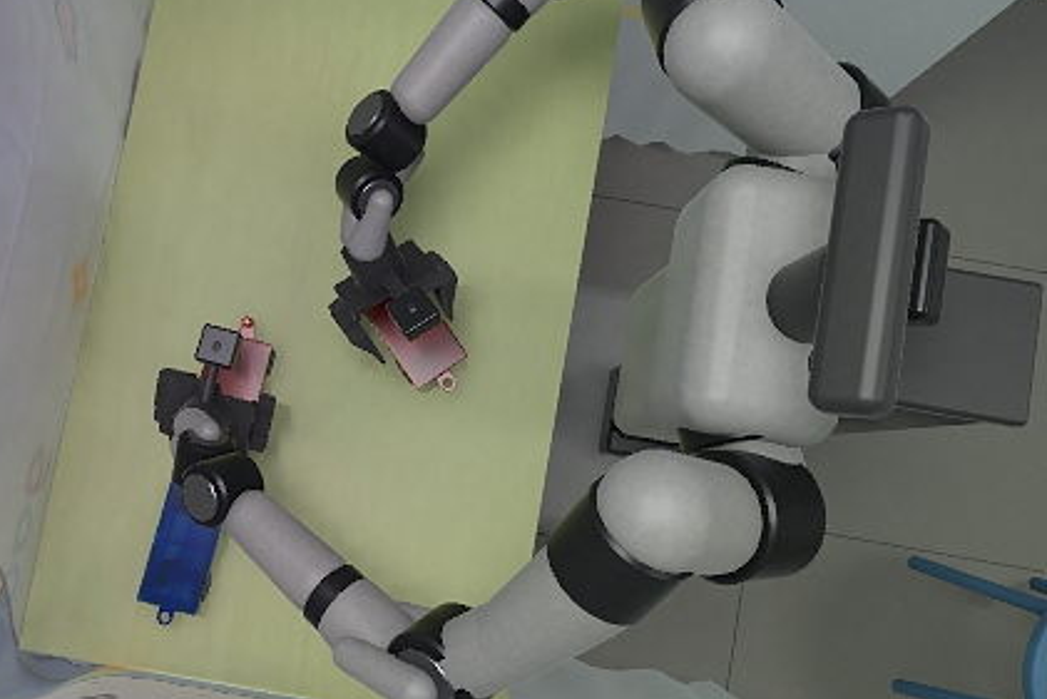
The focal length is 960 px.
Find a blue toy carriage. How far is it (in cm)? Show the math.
Position in the image: (177, 560)
Endpoints: (151, 547), (213, 565)
Span in pixels = √((213 − 151)² + (565 − 547)²) = 65 px
True span ≈ 7.6 cm
Distance = focal length × true span / span in pixels = 960 × 7.6 / 65 = 112.2 cm
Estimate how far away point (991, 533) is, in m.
1.924
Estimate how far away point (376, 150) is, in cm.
92.8
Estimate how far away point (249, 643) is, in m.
1.180
